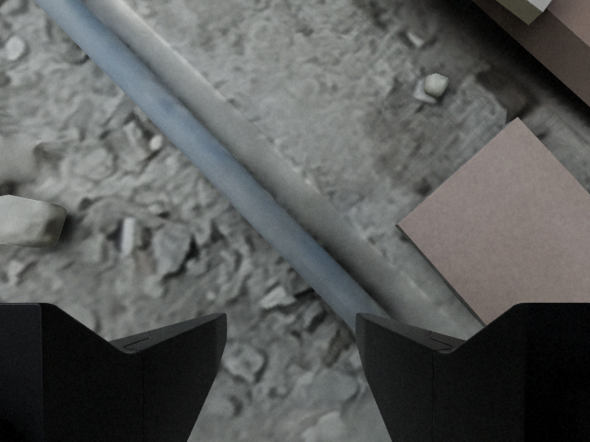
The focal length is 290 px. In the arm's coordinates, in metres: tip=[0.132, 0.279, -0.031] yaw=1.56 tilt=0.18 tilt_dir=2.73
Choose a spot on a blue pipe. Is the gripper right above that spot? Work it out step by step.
Blue pipe: at (113, 64)
Spot straight below the gripper: (285, 304)
Error right in the image ≈ -0.090 m
Error up in the image ≈ 0.126 m
Image right, in the arm's axes = (cos(yaw), sin(yaw)) = (cos(1.56), sin(1.56)) = (0.011, 1.000)
Image up, in the arm's axes = (-sin(yaw), cos(yaw)) = (-1.000, 0.011)
Move = error right × image right + error up × image up = -0.090 × (0.011, 1.000) + 0.126 × (-1.000, 0.011) = (-0.127, -0.089) m
Target = tip + move = (0.132, 0.279) + (-0.127, -0.089) = (0.005, 0.190) m
Distance to move = √((-0.127)² + (-0.089)²) = 0.155 m
Lined up (within 0.02 m)? 0.155 ≥ 0.02, so no
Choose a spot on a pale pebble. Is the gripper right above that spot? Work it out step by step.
Pale pebble: at (19, 215)
Spot straight below the gripper: (285, 304)
Error right in the image ≈ -0.132 m
Error up in the image ≈ 0.047 m
Image right, in the arm's axes = (cos(yaw), sin(yaw)) = (cos(1.56), sin(1.56)) = (0.011, 1.000)
Image up, in the arm's axes = (-sin(yaw), cos(yaw)) = (-1.000, 0.011)
Move = error right × image right + error up × image up = -0.132 × (0.011, 1.000) + 0.047 × (-1.000, 0.011) = (-0.048, -0.131) m
Target = tip + move = (0.132, 0.279) + (-0.048, -0.131) = (0.084, 0.148) m
Distance to move = √((-0.048)² + (-0.131)²) = 0.140 m
Lined up (within 0.02 m)? 0.140 ≥ 0.02, so no
